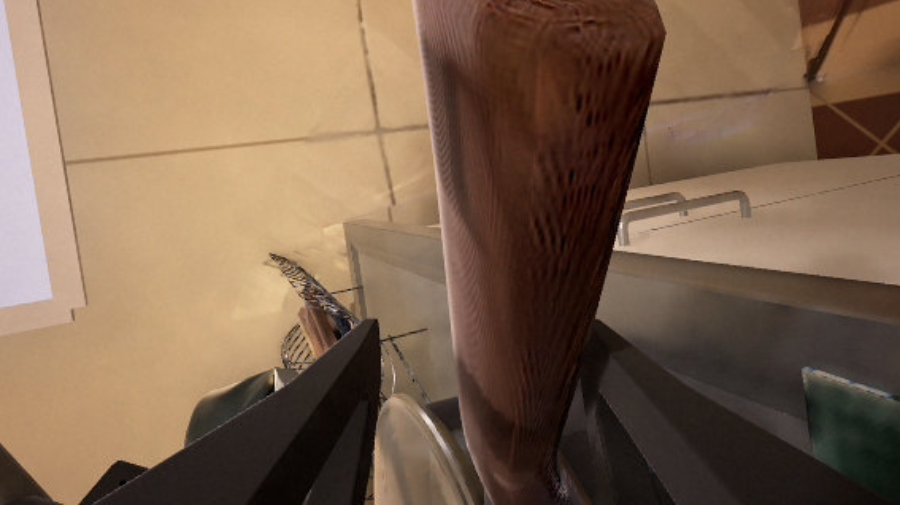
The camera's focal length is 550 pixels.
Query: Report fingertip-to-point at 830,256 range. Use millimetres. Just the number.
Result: 255
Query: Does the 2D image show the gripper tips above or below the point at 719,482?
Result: above
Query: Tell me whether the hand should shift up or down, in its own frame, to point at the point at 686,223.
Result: down
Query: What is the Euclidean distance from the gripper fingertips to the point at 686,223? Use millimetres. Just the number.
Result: 406
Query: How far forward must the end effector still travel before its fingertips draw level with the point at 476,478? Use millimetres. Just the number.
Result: 37
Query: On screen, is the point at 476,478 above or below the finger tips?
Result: below
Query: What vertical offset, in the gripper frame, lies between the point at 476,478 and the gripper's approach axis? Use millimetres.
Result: down by 92
